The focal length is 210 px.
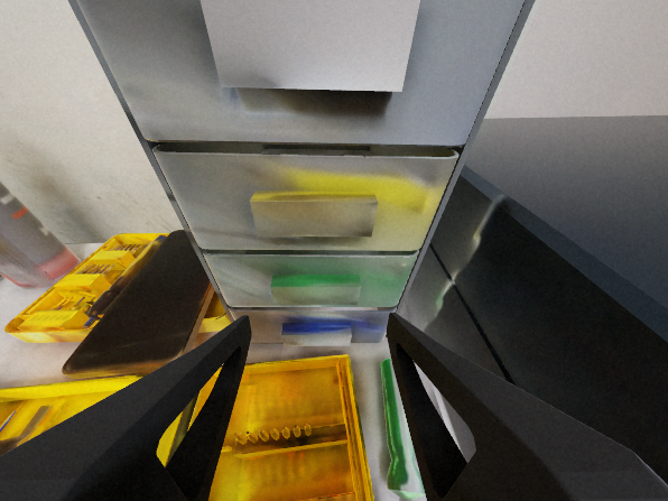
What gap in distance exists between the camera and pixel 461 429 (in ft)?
0.44

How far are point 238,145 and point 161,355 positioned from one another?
16.9 cm

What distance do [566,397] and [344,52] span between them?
13.2 centimetres

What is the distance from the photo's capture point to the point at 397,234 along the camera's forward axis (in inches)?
4.46

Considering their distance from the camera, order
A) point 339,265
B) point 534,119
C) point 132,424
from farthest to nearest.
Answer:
point 534,119 > point 339,265 > point 132,424

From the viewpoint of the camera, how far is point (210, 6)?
0.05 metres

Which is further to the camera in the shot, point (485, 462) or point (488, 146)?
point (488, 146)

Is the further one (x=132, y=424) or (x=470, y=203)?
(x=470, y=203)

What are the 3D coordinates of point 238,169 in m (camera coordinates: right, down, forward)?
(-0.041, -0.033, 0.087)

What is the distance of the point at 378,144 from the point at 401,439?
0.552 ft

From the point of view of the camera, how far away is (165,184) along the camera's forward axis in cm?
9.7

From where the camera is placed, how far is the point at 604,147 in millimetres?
168

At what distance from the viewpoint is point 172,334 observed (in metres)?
0.15

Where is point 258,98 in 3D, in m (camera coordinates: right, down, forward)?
(-0.026, -0.051, 0.072)

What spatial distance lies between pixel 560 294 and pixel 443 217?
0.09 metres

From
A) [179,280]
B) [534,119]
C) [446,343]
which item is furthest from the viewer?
[534,119]

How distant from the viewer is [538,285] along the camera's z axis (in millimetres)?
87

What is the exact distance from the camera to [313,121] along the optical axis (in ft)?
0.25

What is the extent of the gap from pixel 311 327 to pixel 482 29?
0.552 feet

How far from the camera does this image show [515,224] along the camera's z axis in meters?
0.10

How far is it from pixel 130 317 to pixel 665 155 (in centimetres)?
40.5

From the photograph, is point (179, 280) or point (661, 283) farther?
point (179, 280)

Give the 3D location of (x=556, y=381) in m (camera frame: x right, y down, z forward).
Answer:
(0.080, 0.048, 0.080)
